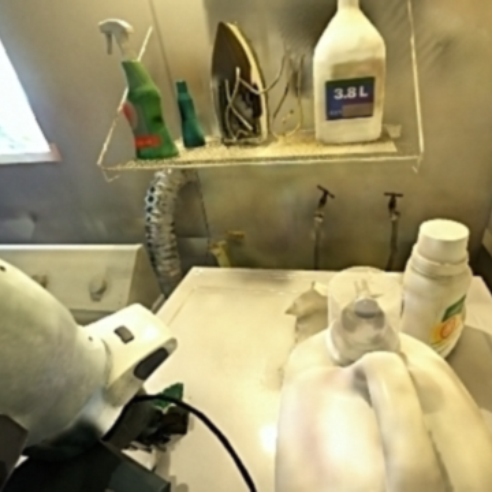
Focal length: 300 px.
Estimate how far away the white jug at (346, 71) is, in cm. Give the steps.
True size ~ 13.8 cm
Edge pixels: (313, 71), (385, 71)
Size in pixels = 385 - 313 = 72 px
Distance from the camera = focal length * true size / size in pixels = 300 * 13.8 / 72 = 57.5 cm
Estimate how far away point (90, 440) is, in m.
0.23
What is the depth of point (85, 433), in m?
0.22
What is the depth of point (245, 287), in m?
0.69
